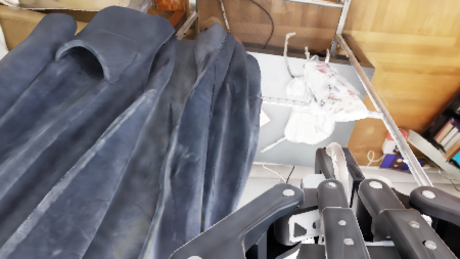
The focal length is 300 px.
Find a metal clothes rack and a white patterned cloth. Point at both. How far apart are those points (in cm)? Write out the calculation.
Metal clothes rack: at (411, 161), depth: about 71.2 cm
White patterned cloth: at (342, 109), depth: about 86.4 cm
Offset across the image: about 18.9 cm
Depth offset = 86.4 - 71.2 = 15.2 cm
Straight-line distance = sqrt(offset across the image^2 + depth offset^2) = sqrt(18.9^2 + 15.2^2) = 24.3 cm
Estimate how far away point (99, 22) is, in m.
0.790
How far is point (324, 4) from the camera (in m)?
1.404
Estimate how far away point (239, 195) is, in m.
0.614
